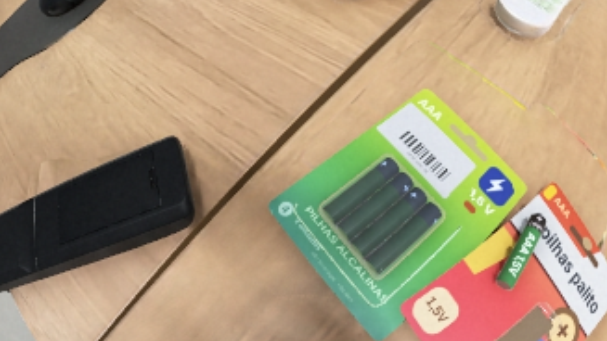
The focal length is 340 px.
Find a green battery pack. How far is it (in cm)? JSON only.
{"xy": [381, 230], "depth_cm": 15.0}
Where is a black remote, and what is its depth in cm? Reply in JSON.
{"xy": [30, 245], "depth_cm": 13.9}
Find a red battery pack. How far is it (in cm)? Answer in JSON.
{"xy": [464, 334], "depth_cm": 13.6}
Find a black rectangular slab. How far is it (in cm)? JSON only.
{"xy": [95, 199], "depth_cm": 14.6}
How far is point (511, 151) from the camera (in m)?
0.186
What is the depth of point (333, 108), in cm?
19.8
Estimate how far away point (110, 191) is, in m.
0.148
